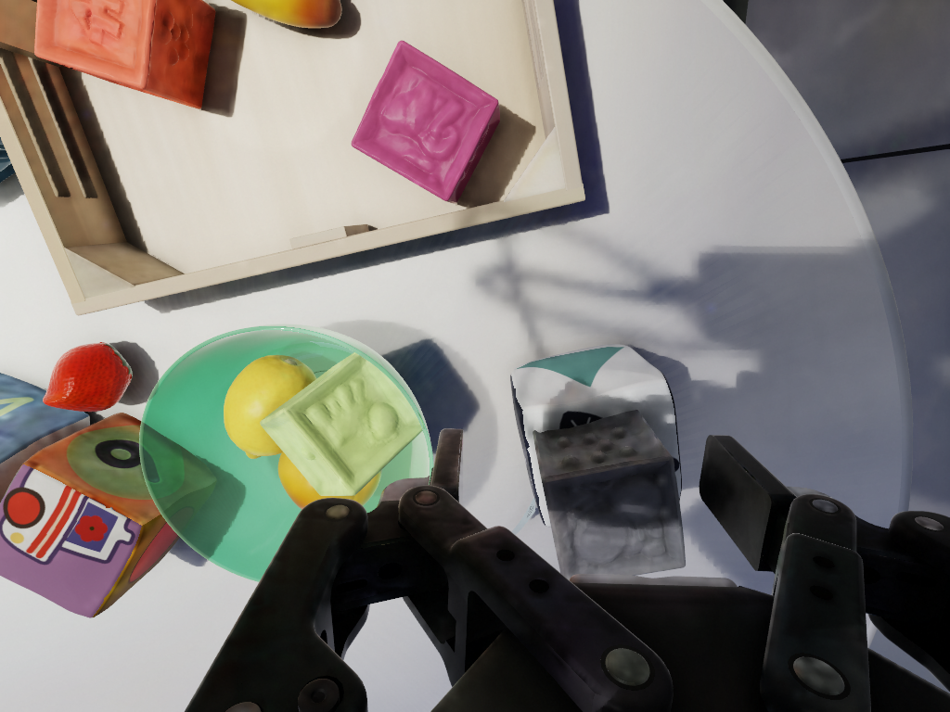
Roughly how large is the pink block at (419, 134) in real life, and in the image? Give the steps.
Real span ≈ 5.3 cm
Edges: (397, 173), (456, 73)
Apparent span = √((456 − 397)² + (173 − 73)²) = 116 px
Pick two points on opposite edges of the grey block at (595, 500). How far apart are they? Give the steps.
Real span ≈ 5.4 cm
Edges: (547, 510), (677, 485)
Apparent span = √((677 − 547)² + (510 − 485)²) = 132 px
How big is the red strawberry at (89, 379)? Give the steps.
Real span ≈ 4.4 cm
Edges: (79, 411), (102, 342)
Apparent span = √((102 − 79)² + (411 − 342)²) = 73 px
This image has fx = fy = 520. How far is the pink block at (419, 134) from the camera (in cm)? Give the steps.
Depth = focal length × real span / apparent span = 520 × 5.3 / 116 = 23.8 cm
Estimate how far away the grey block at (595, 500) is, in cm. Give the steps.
Depth = focal length × real span / apparent span = 520 × 5.4 / 132 = 21.3 cm
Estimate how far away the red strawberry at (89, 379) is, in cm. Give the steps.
Depth = focal length × real span / apparent span = 520 × 4.4 / 73 = 31.3 cm
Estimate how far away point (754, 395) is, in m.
0.34
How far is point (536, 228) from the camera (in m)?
0.31
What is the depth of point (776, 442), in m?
0.34
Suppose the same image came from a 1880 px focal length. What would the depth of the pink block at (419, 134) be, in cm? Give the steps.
Depth = focal length × real span / apparent span = 1880 × 5.3 / 116 = 85.9 cm
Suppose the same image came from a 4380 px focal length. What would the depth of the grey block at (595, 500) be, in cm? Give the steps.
Depth = focal length × real span / apparent span = 4380 × 5.4 / 132 = 179.2 cm
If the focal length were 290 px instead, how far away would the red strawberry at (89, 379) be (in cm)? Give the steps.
Depth = focal length × real span / apparent span = 290 × 4.4 / 73 = 17.5 cm
